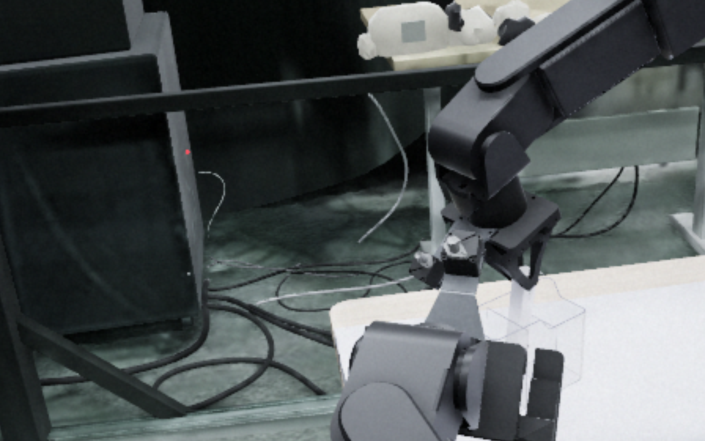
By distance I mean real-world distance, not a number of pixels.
<question>Length of the straight line joining the spot at x=345, y=230 and the spot at x=258, y=372? Tell me briefly.</question>
<answer>roughly 0.80m</answer>
<question>Say how far the spot at x=276, y=421 is from the spot at x=161, y=333. Tell me briefly.</question>
<answer>Roughly 0.55m in a straight line.</answer>
<question>I'd like to know which is nearer the camera: the spot at x=542, y=112 or the spot at x=161, y=333. Answer in a sentence.</question>
<answer>It looks like the spot at x=542, y=112 is nearer.</answer>
<question>Let me know the depth of the spot at x=345, y=230. Answer in a sentence.</question>
<answer>The camera is 2.80m from the spot at x=345, y=230.</answer>
<question>distance camera the spot at x=49, y=213
Tell me briefly.</question>
<answer>Approximately 2.14m.</answer>
<question>what is distance of the spot at x=258, y=372 to the camera
Tell me briefly.</question>
<answer>Roughly 2.09m.</answer>
<question>Depth estimate for the spot at x=11, y=320, please. Tell me briefly.</question>
<answer>About 1.80m.</answer>
<question>Guess how far the spot at x=276, y=421 is from the lens. Answer in a sentence.</question>
<answer>That's 1.91m.</answer>
